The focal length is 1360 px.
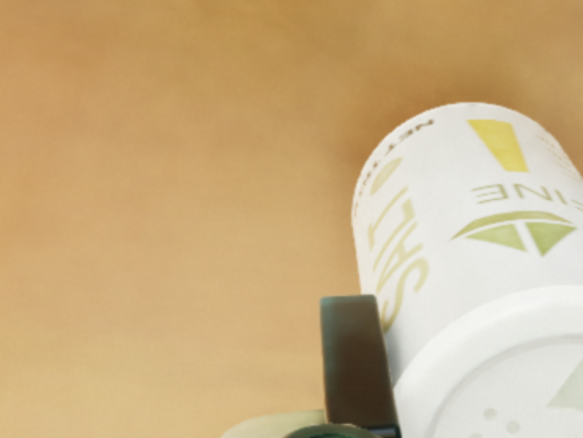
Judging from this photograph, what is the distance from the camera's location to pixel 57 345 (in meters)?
0.27

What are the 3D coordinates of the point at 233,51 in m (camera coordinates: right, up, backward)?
(-0.011, 0.031, -0.253)

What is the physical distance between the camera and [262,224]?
264 mm

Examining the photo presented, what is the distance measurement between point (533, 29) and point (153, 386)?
103mm

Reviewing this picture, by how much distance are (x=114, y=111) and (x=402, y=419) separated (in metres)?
0.13

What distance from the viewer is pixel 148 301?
26.9cm

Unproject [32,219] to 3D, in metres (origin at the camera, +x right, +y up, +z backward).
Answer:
(-0.050, 0.000, -0.263)

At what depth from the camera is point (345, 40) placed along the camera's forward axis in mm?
252

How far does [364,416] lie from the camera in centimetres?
13.7

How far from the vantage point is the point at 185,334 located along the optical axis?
0.890 ft

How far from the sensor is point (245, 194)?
262 millimetres

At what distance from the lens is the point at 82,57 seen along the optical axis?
0.829 ft

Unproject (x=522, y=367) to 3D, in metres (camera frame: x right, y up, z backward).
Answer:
(0.025, -0.016, -0.145)

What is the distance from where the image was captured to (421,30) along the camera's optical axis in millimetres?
252
